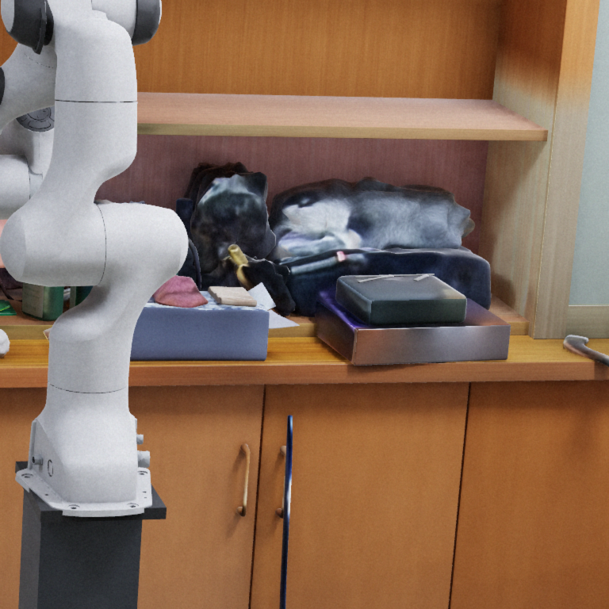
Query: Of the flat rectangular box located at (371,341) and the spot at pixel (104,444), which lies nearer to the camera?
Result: The spot at pixel (104,444)
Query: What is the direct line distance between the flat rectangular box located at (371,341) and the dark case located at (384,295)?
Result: 0.08 m
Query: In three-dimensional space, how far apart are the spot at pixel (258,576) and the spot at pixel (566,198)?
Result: 0.84 m
